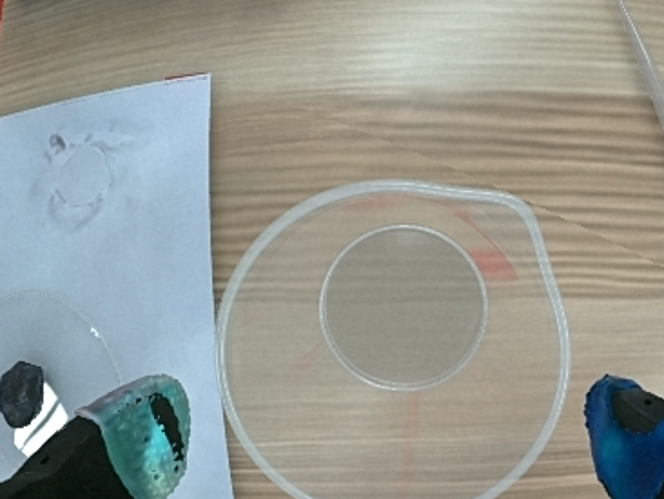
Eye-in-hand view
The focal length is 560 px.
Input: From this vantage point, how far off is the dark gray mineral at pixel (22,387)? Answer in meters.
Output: 0.211
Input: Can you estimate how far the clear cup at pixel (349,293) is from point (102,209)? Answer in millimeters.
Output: 110
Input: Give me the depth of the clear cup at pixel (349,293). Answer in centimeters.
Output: 20.3
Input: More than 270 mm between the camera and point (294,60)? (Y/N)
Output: N
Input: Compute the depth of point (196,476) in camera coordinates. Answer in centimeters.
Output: 22.2
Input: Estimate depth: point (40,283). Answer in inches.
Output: 9.1
